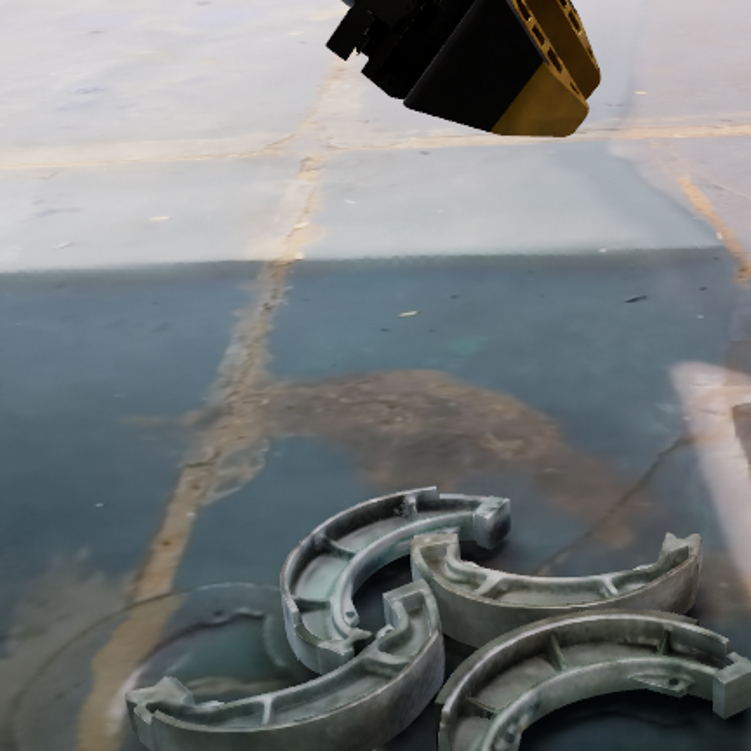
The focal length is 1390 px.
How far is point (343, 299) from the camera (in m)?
0.878
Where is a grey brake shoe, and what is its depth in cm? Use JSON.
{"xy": [569, 661], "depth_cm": 53.0}
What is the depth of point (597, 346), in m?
0.808
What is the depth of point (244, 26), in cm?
156.7
